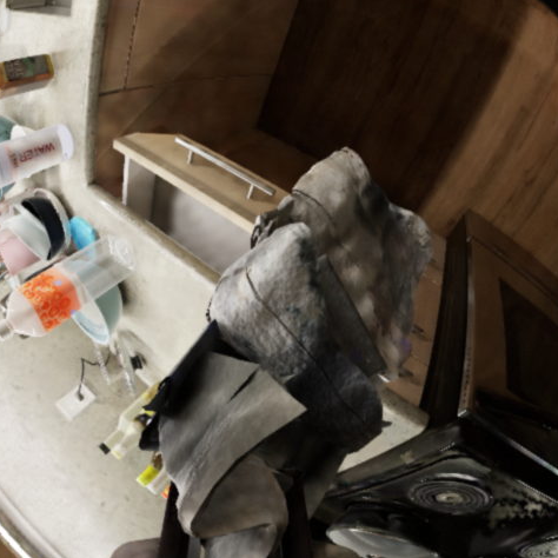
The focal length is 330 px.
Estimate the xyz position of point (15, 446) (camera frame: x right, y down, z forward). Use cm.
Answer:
(-72.4, 50.0, 65.1)

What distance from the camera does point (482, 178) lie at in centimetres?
95.8

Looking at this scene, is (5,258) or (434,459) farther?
(5,258)

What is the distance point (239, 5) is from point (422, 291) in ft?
2.82

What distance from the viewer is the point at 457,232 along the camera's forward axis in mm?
1004

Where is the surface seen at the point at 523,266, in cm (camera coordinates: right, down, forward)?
(77.5, -2.2, 86.1)

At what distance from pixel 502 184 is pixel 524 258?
10.19 inches

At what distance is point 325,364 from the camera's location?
11.0 cm

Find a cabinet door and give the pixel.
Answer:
(219,8)

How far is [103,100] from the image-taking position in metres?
0.51

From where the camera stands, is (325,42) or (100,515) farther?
(325,42)

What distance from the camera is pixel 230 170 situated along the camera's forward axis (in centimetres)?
49.7

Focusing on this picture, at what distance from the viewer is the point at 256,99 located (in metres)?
1.02

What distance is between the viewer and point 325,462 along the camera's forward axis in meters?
0.13

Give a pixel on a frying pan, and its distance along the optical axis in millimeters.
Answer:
(389, 523), 511 millimeters

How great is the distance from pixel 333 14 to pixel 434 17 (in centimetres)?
34.9

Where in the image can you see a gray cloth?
[307,398]

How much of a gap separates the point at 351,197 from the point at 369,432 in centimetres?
15.6

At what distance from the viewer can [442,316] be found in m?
0.74

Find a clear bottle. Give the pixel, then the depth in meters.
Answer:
(57, 286), 0.473 meters

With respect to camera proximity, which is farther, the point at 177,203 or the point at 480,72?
the point at 480,72
